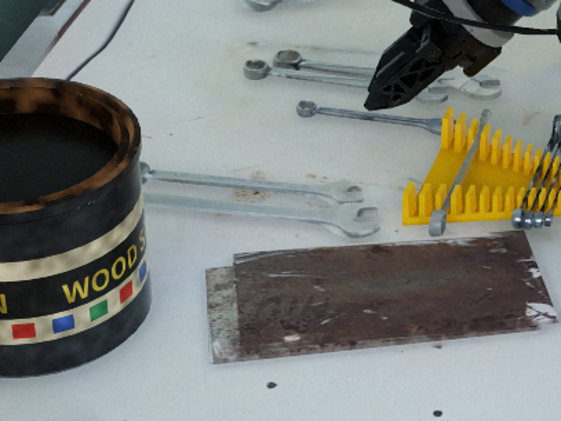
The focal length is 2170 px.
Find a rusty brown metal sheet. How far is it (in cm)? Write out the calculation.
Pixel: (510, 279)
Endpoints: (233, 302), (541, 275)
Apparent span = √((541 - 233)² + (302 - 275)²) = 309 px
Physical span ≈ 19.4 cm
Distance from the camera = focal length × physical span / apparent span = 2170 × 19.4 / 309 = 136.2 cm
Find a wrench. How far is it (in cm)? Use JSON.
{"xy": [299, 62], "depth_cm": 158.7}
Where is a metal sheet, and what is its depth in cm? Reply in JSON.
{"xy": [223, 315], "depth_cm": 133.7}
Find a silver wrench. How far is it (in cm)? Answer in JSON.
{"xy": [312, 108], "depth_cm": 153.5}
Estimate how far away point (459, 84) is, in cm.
156.5
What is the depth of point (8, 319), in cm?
126.2
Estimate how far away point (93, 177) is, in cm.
124.9
